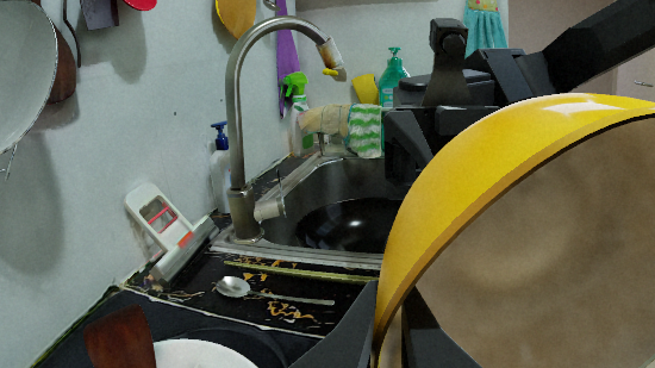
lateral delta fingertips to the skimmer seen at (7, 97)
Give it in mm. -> Left by 373 millimetres.
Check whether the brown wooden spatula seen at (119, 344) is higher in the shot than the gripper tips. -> No.
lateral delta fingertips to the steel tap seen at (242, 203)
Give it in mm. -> Left by 218 millimetres.
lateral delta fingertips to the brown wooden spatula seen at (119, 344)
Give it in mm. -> Left by 244 millimetres.
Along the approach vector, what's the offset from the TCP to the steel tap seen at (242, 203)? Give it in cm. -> 33.0 centimetres.
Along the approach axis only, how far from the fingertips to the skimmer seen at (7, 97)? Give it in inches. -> 4.2 inches.
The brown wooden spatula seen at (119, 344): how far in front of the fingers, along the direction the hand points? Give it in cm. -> 4.9 centimetres.
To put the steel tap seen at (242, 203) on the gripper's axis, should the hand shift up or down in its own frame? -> Down.
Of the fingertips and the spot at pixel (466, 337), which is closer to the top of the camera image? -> The fingertips.
